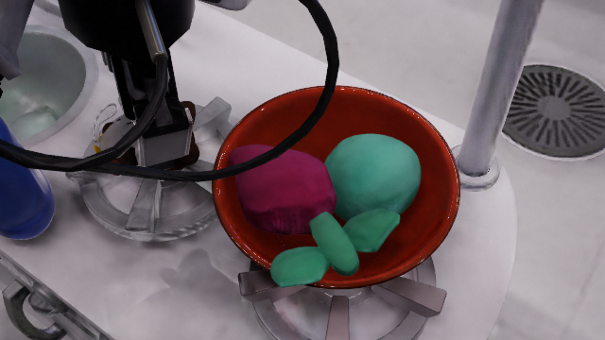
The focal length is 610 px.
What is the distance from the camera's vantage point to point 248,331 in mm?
413

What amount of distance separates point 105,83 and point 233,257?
0.716 ft

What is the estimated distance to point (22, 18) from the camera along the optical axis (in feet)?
0.905

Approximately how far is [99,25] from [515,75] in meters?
0.256

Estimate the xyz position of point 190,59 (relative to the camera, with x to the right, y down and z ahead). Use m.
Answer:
(-0.104, -0.102, 0.570)

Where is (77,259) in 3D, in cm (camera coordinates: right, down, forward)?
(-16.4, 6.5, 44.7)

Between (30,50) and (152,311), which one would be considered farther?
(30,50)

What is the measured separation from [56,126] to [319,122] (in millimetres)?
232

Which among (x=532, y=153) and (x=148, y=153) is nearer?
(x=148, y=153)

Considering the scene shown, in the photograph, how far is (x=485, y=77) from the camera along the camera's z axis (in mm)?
407

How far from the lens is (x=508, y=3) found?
359 millimetres

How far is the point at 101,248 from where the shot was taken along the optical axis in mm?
452

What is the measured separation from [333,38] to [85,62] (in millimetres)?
368

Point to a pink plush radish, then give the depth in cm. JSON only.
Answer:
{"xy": [301, 210], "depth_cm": 36.6}

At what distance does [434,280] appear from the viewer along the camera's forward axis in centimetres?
42.2

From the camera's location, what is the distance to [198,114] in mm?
496

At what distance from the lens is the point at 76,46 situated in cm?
58.0

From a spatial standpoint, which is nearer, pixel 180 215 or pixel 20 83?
pixel 180 215
